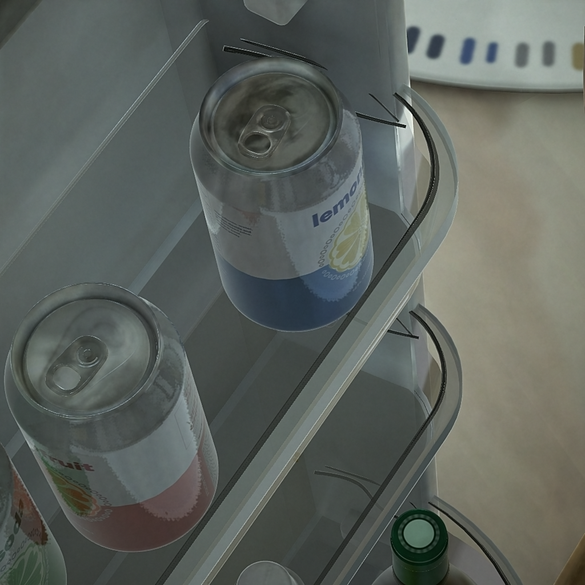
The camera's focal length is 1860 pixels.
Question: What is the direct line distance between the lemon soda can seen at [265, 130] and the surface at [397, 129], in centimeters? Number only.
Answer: 7.9

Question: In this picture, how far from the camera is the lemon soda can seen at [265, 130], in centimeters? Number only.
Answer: 69.8

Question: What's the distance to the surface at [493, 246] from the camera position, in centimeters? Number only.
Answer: 204.0

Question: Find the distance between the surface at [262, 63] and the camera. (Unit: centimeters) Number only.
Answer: 71.1

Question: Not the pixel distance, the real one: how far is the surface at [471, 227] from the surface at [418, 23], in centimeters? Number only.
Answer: 28.2

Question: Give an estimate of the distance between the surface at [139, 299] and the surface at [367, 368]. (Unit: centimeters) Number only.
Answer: 33.1

